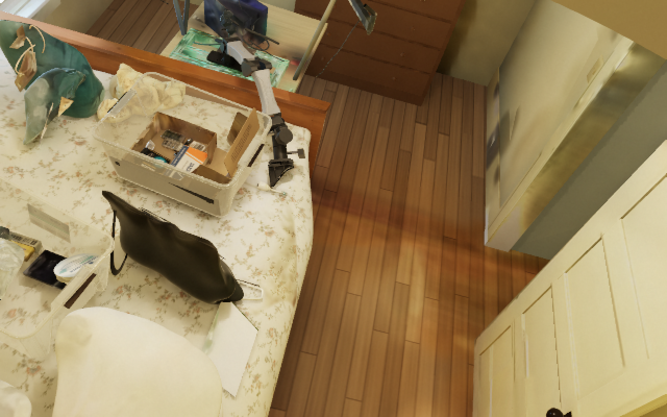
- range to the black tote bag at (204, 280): 1.7 metres
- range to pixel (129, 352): 1.4 metres
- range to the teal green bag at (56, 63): 2.1 metres
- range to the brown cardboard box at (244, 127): 1.9 metres
